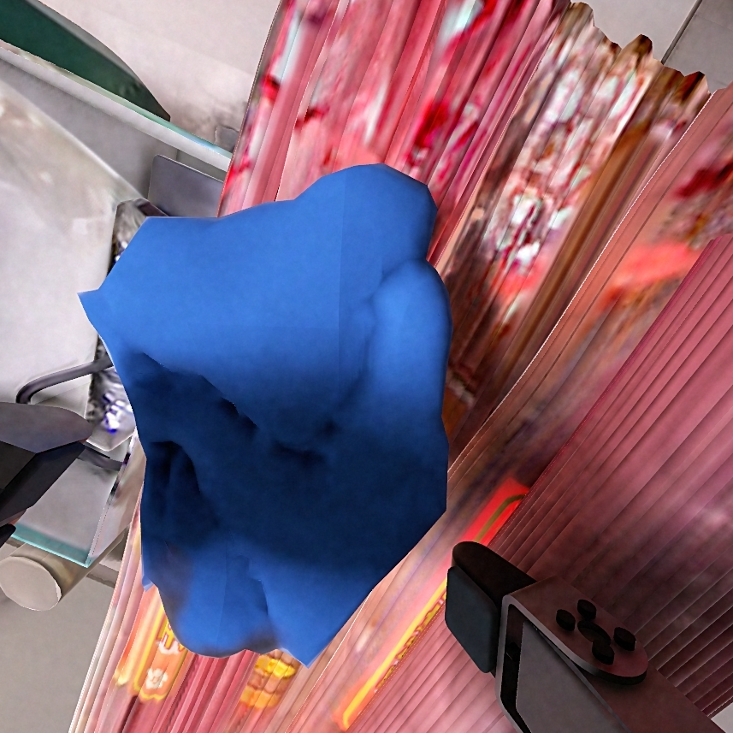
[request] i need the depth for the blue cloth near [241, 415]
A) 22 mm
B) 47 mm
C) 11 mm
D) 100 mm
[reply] D)
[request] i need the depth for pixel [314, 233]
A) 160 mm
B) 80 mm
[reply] B)
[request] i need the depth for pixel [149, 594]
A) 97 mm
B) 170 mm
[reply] B)
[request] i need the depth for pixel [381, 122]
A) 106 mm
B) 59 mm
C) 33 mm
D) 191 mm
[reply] A)
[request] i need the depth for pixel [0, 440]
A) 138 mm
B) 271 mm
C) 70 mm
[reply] C)
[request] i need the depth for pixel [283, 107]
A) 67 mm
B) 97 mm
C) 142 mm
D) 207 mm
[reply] C)
